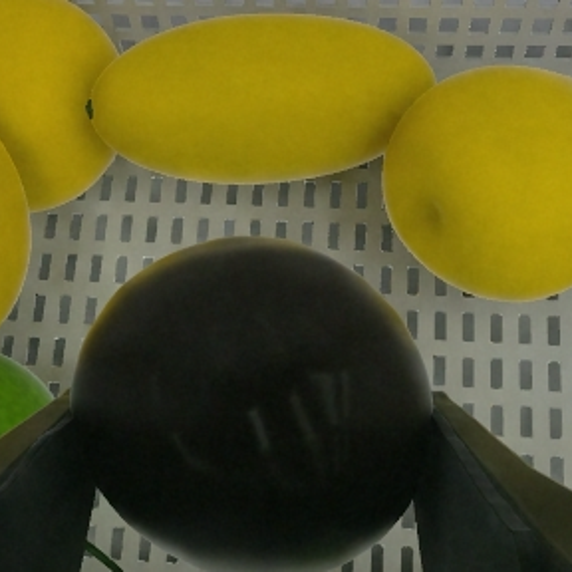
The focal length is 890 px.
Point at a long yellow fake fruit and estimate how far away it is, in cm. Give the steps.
Position in the image: (346, 112)
Endpoints: (261, 14), (261, 184)
Size in the image = 184 − 14 = 170 px
True size ≈ 5.4 cm
Distance from the camera = focal length × true size / size in the image = 890 × 5.4 / 170 = 28.3 cm
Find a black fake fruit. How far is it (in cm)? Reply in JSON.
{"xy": [263, 384], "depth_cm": 11.6}
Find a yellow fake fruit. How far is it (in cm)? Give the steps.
Position in the image: (519, 155)
Endpoints: (479, 297), (536, 67)
Size in the image = √((536 − 479)² + (297 − 67)²) = 237 px
True size ≈ 7.1 cm
Distance from the camera = focal length × true size / size in the image = 890 × 7.1 / 237 = 26.7 cm
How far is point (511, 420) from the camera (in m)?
0.295
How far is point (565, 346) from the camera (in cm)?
30.1
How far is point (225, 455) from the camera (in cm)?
11.6
